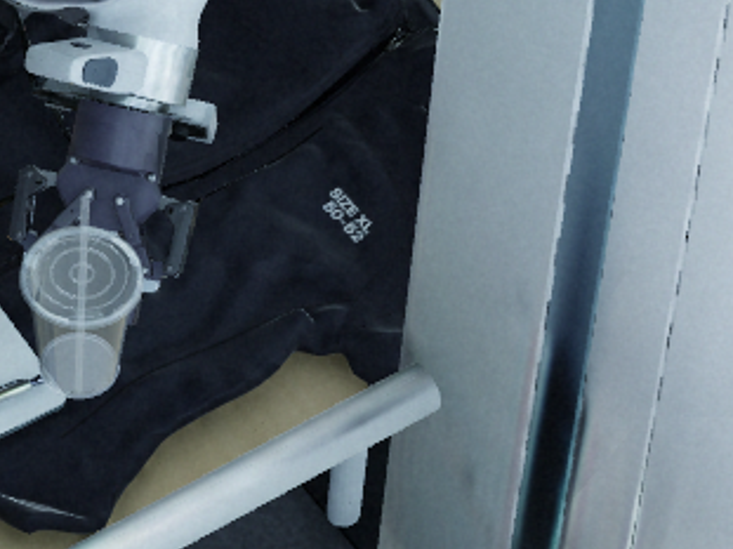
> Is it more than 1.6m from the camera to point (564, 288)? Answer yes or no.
Yes.
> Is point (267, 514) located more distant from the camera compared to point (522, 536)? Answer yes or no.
Yes.
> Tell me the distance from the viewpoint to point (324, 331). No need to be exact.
4.5m.
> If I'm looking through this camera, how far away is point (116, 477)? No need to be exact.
4.4m.
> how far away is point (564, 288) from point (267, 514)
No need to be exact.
1.3m.
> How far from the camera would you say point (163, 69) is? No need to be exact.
4.3m.
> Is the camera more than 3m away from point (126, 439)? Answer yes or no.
Yes.
